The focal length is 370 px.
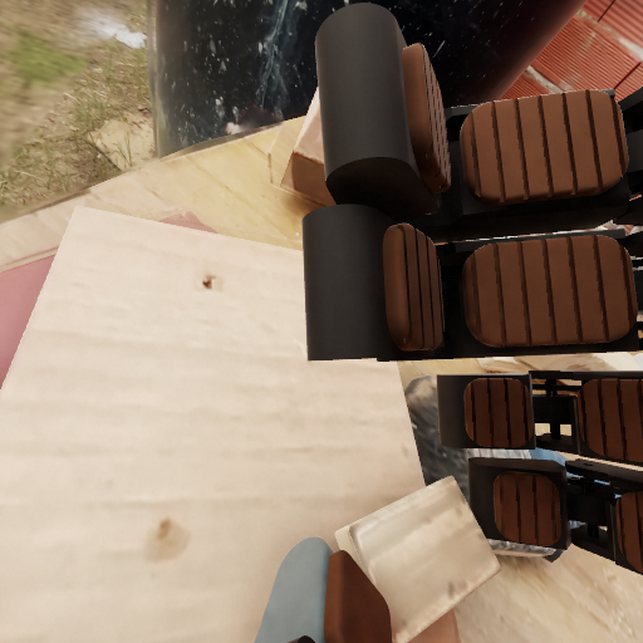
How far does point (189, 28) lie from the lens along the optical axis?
0.80m

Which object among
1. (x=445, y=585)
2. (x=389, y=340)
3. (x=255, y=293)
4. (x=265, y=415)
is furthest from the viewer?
(x=255, y=293)

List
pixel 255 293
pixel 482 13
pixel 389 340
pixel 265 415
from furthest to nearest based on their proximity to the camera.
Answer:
pixel 482 13 > pixel 255 293 > pixel 265 415 > pixel 389 340

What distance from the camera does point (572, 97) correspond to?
62 mm

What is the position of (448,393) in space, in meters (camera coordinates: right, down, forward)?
(0.035, 0.020, 0.102)

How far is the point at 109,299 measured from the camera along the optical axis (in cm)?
12.8

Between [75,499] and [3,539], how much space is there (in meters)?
0.01

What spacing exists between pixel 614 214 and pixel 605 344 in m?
0.03

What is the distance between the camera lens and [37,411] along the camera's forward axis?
10.2cm

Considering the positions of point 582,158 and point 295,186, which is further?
point 295,186

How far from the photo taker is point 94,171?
3.985ft

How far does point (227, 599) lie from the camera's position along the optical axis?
0.09m

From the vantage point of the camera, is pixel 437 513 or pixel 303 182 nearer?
pixel 437 513

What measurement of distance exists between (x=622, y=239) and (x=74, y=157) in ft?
5.03

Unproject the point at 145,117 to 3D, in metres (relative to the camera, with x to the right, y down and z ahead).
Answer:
(-0.699, -0.808, 1.468)

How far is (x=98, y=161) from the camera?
124.6 cm

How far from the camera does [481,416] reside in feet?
0.32

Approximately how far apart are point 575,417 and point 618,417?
0.44 inches

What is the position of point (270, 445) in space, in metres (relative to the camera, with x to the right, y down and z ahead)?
(-0.016, 0.040, 0.120)

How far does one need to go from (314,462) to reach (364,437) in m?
0.02

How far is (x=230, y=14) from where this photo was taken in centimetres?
71.7

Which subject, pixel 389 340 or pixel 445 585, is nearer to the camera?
pixel 389 340

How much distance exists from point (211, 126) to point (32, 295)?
927 millimetres
